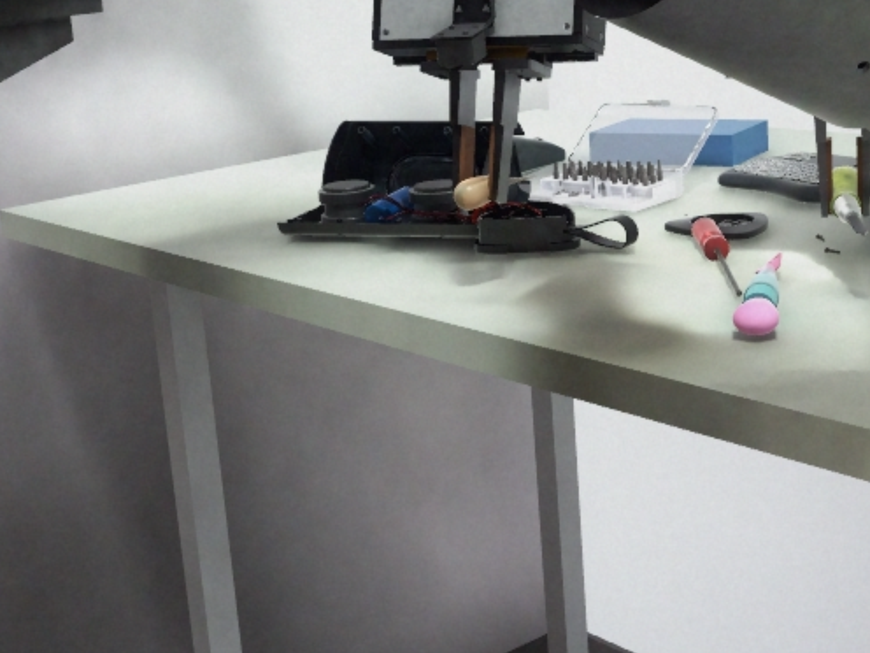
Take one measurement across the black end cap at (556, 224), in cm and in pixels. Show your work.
Actual size ≈ 11.1 cm
Edges: (478, 228), (634, 222)
Apparent size = √((634 - 478)² + (228 - 222)²) = 156 px
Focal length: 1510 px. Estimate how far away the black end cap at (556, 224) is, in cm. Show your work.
Depth = focal length × actual size / apparent size = 1510 × 11.1 / 156 = 107.4 cm
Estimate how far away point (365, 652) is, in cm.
174.6
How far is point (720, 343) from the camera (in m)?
0.813
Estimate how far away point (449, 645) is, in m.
1.828
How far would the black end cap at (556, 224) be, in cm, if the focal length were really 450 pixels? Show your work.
Depth = focal length × actual size / apparent size = 450 × 11.1 / 156 = 32.0 cm
